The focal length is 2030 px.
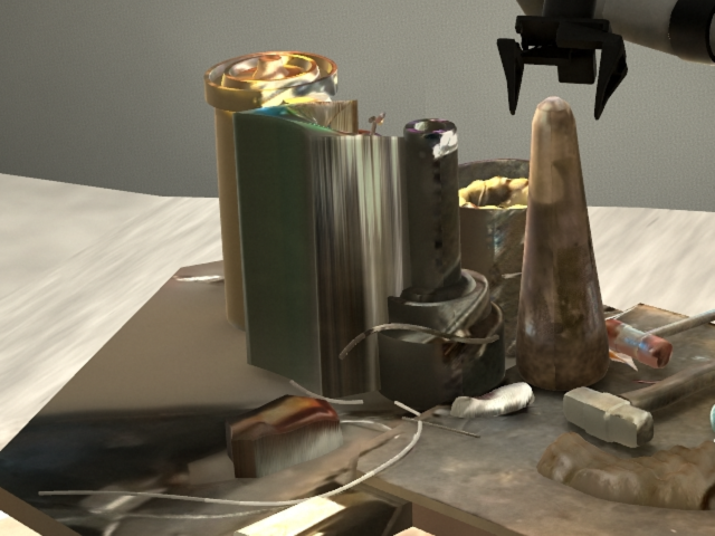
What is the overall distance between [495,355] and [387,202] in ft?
0.700

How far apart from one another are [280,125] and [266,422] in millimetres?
327

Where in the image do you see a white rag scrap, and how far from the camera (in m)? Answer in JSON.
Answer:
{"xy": [482, 407], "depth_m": 2.213}

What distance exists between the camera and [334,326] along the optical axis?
226.1 cm

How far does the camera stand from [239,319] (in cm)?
248.4

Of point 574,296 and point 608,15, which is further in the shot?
point 608,15

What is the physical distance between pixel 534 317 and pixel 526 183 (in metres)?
0.265

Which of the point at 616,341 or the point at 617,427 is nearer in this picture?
the point at 617,427

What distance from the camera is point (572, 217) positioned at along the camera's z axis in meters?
2.193

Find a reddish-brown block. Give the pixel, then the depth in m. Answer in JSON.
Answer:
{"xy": [285, 426], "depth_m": 2.158}

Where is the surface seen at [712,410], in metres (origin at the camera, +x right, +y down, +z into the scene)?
(0.381, 0.153, 2.183)

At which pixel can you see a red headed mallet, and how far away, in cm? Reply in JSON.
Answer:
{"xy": [621, 334], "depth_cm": 231.1}

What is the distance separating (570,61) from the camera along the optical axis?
228.7cm

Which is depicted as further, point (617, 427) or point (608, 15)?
point (608, 15)

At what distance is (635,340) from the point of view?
7.548 ft

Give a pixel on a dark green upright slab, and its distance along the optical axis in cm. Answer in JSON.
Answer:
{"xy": [307, 298], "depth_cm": 227.1}

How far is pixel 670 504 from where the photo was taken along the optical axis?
2013 mm

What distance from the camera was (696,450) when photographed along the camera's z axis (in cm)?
206.0

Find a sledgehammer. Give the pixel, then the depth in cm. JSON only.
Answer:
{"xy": [622, 419], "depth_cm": 211.8}

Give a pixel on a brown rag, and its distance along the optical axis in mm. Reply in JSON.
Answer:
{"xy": [573, 467], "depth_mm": 2072}

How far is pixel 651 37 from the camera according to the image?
2.443 metres

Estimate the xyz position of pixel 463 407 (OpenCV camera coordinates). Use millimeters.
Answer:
(115, 151, 2213)

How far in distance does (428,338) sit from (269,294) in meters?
0.201
